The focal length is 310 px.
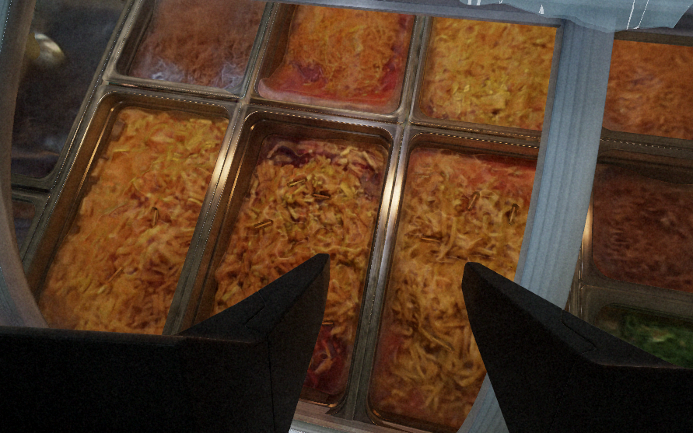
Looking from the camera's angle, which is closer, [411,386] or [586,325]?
[586,325]

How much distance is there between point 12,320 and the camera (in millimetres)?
271

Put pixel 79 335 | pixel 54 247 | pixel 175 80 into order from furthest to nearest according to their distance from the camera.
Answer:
pixel 175 80 → pixel 54 247 → pixel 79 335

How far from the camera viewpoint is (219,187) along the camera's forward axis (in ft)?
1.981

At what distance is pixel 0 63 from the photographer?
225 millimetres

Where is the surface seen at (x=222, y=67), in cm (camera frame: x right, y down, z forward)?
(-27.4, -33.6, 71.5)

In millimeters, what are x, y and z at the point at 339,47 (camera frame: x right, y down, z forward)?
(-13, -380, 700)

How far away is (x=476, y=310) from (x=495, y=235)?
1.699ft

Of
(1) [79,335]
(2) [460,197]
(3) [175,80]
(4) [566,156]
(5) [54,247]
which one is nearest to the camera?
(1) [79,335]

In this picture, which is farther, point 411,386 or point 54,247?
point 54,247

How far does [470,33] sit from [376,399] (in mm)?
749

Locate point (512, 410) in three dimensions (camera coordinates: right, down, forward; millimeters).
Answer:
(40, 46, 74)

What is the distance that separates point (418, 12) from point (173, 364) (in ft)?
0.757

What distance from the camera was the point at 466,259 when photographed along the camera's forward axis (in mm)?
553

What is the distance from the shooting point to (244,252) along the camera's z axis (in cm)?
63.4

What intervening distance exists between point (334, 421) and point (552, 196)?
458 millimetres

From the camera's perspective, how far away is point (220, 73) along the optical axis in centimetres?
71.1

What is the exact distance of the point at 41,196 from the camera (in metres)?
0.645

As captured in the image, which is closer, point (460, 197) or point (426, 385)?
point (426, 385)

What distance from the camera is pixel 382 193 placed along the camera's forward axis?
59.1 cm

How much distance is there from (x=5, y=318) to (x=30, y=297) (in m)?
0.028

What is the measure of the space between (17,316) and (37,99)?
2.528 feet

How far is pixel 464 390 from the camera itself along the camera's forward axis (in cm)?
51.7
